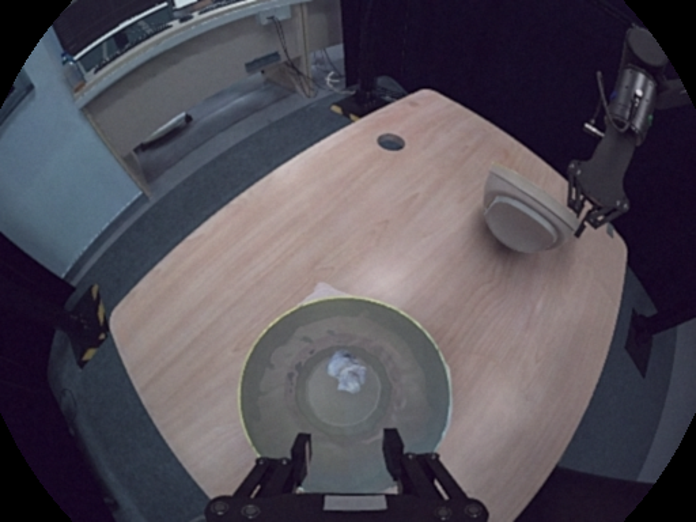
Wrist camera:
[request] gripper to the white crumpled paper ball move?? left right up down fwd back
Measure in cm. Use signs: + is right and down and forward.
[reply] (-0.8, -1.1, 11.8)
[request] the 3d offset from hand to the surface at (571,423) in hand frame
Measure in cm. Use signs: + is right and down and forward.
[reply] (30.8, 11.4, 11.0)
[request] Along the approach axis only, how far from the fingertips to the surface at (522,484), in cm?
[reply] 8.9
